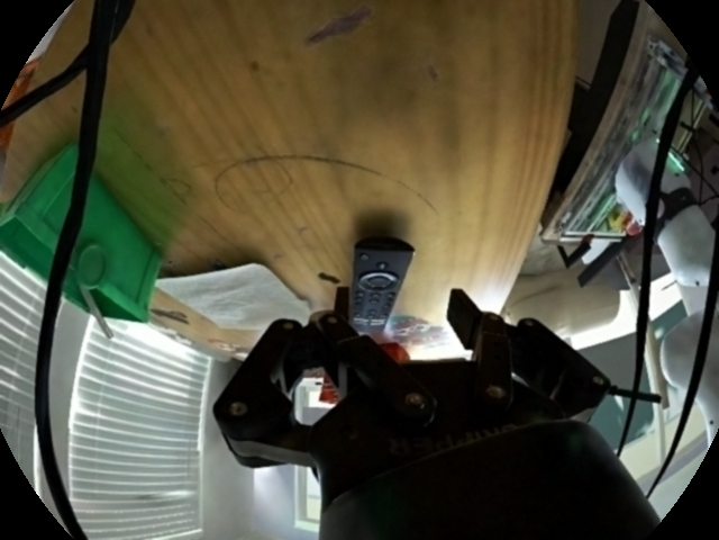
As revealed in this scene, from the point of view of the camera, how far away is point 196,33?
6.2 centimetres

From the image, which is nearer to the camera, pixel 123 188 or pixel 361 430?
pixel 361 430

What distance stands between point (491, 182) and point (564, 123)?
0.178 feet

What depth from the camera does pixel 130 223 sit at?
0.492 ft

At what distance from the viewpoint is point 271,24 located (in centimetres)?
6.6

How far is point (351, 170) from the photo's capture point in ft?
0.426

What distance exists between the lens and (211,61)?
74 mm

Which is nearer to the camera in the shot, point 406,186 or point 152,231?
point 406,186

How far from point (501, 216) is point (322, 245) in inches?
4.78

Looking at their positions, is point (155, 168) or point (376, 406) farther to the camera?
point (155, 168)

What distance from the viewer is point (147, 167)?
115 millimetres

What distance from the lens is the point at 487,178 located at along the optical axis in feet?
0.426

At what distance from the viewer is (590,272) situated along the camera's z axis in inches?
26.07

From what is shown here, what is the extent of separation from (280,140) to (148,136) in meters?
0.075

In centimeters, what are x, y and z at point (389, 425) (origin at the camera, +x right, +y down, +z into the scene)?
(0.8, 4.2, 6.5)

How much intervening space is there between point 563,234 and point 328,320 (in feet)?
2.109

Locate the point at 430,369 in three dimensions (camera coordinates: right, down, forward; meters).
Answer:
(0.025, 0.035, 0.089)
